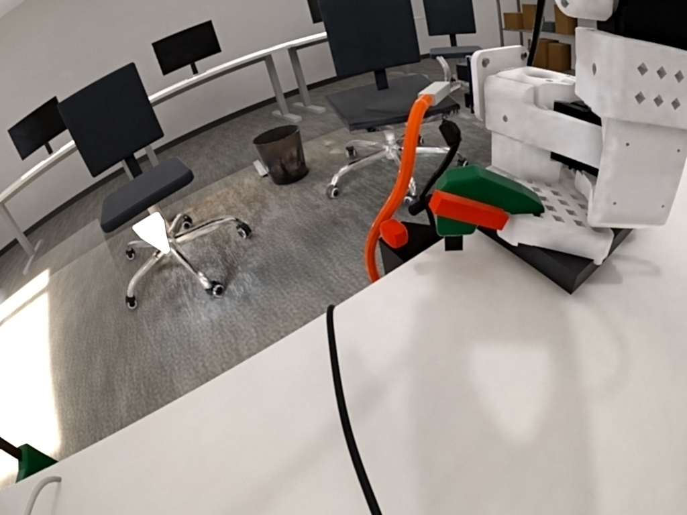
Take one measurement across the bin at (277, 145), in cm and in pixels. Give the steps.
Physical span ≈ 26.1 cm
Opposite edges: (263, 164), (302, 144)
Span in the image = √((302 − 263)² + (164 − 144)²) = 44 px
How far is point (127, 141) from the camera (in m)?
1.385
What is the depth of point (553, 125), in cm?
13.3
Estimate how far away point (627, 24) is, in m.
0.062
